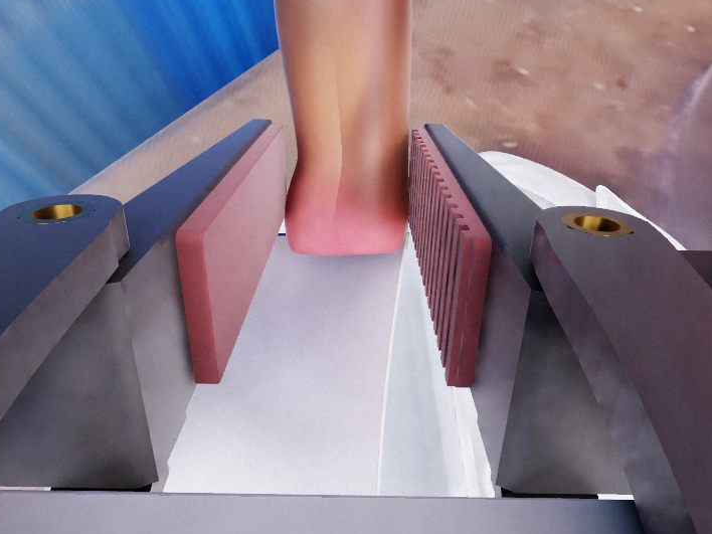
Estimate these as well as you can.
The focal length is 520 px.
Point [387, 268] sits 13 centimetres from the camera.
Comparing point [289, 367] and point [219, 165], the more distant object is point [289, 367].
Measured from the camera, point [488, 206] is 7 centimetres away.
